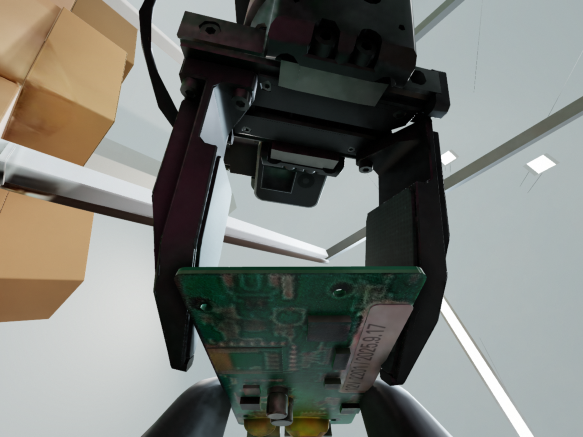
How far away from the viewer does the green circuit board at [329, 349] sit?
0.057 m
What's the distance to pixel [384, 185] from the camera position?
0.088 m
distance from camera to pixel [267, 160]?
0.100 m
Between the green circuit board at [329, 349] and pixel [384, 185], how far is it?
0.062 m
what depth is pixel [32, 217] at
1.091 m
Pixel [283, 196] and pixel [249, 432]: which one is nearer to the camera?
Pixel [249, 432]
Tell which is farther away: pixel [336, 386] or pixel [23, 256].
Pixel [23, 256]
